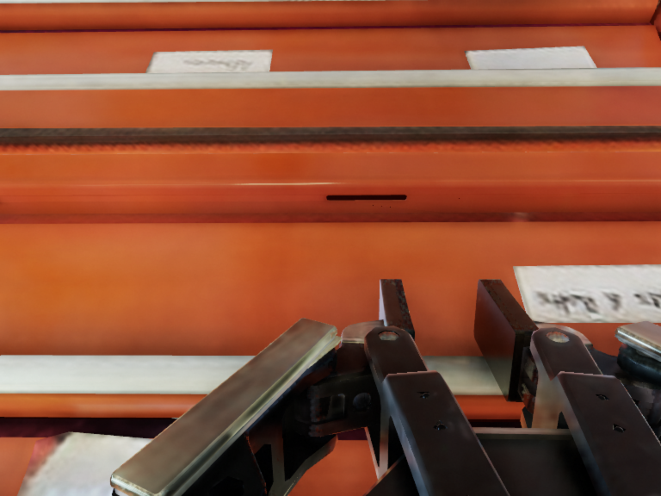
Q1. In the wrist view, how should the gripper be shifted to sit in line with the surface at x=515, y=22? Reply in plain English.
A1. 2.9 inches right and 4.1 inches up, then it's aligned.

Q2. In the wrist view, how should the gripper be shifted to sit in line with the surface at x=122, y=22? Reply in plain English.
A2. 6.7 inches left and 4.1 inches up, then it's aligned.

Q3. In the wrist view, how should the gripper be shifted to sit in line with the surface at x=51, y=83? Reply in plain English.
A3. 7.1 inches left and 2.7 inches up, then it's aligned.

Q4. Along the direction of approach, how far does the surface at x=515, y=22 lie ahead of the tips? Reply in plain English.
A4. 7.6 inches in the pointing direction.

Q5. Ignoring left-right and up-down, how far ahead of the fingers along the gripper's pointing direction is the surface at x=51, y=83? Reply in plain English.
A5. Still 4.4 inches.

